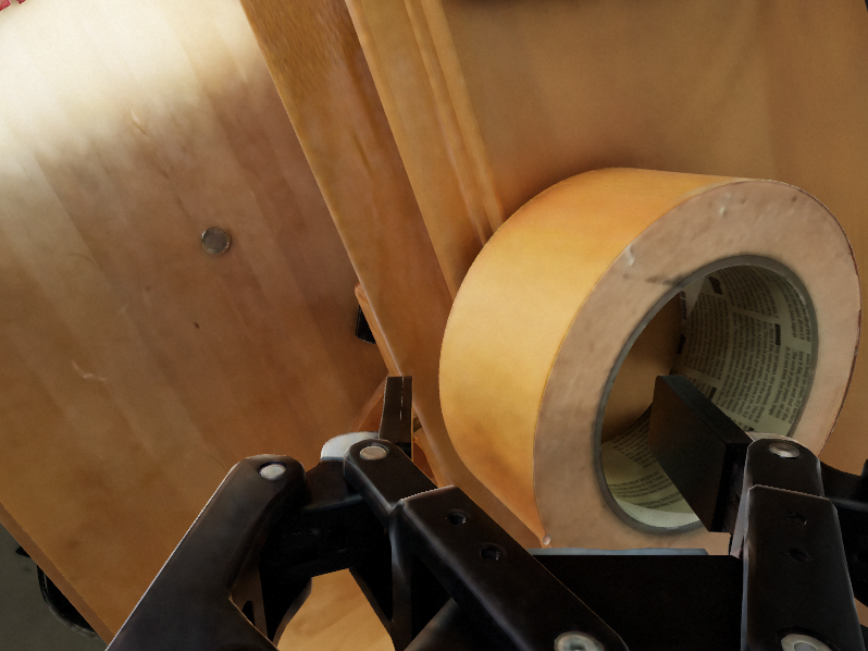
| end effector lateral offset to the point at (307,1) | 6.3 cm to the left |
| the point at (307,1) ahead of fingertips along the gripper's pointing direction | 5.5 cm |
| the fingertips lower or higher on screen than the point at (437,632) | higher |
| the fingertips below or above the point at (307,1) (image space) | below |
